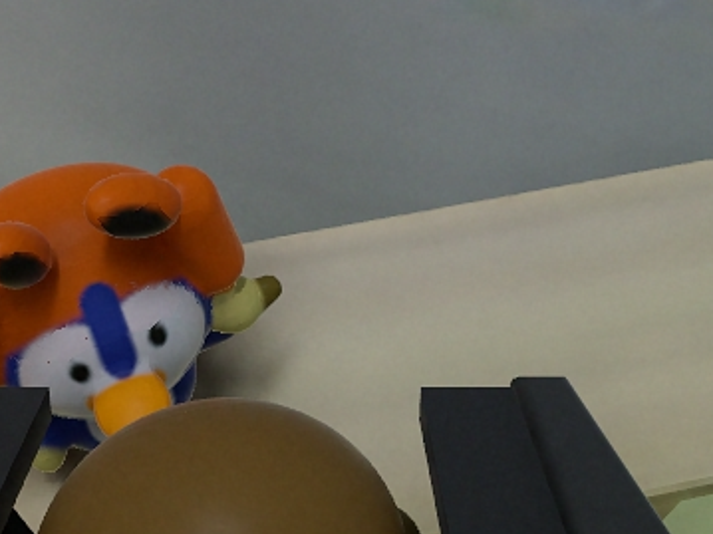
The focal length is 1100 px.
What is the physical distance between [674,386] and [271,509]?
0.352ft

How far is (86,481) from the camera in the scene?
72 mm

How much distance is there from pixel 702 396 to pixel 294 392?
0.059 m

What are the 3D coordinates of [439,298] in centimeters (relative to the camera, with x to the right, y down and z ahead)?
(1.3, 0.5, 16.8)

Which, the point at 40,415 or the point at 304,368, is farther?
the point at 304,368

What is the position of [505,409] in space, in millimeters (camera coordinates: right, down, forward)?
(12, 11, 87)

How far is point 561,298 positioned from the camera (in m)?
0.169

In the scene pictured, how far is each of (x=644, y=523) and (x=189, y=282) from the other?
0.234ft

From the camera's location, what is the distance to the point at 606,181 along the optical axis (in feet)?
0.589

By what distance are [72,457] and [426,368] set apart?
2.06 inches

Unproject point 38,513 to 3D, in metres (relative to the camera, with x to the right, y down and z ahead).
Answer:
(-0.044, 0.034, 0.150)

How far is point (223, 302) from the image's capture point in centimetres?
13.5

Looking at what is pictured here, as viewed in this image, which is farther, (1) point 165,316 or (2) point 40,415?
(1) point 165,316

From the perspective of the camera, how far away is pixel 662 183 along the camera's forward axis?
180 mm

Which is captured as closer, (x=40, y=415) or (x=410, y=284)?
(x=40, y=415)

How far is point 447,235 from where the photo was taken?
0.570 feet

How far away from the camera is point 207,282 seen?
0.131 meters

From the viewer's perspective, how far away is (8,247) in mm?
110

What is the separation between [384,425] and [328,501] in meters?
0.088

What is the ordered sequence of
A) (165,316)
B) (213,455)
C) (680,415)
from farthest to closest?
1. (680,415)
2. (165,316)
3. (213,455)

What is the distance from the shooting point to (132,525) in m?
0.068

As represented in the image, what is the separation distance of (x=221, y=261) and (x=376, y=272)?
0.149ft

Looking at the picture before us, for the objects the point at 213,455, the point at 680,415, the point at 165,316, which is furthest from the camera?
the point at 680,415
